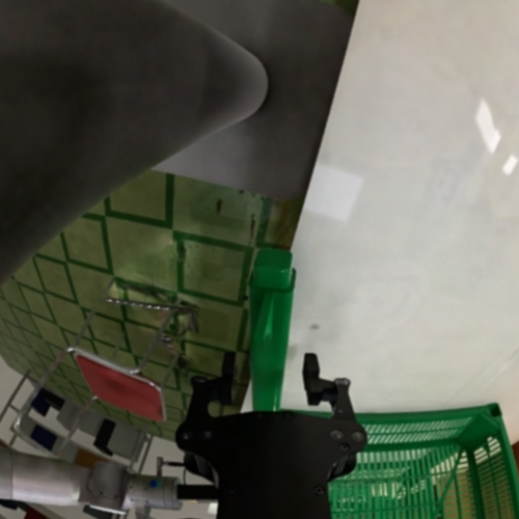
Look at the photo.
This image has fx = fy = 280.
> Distance from the jaw tips to point (415, 447) along the approach axis?
12 millimeters
> Is the gripper to the left of point (182, 37) in the image? Yes or no?
no
> How far does point (400, 448) lie from the point of view of this shot?
251 millimeters
> Along the gripper's pointing direction, would point (182, 37) lie beyond a 18 millimeters advance? Yes or no?
yes
> What direction, left or right, puts the gripper in line with point (415, 447)?
right
> Sideways and up-down adjustment to point the claw at point (400, 448)?
right: 147 millimeters and down: 154 millimeters
> In camera terms, does the TCP go up or down to point at point (415, 447)?
down
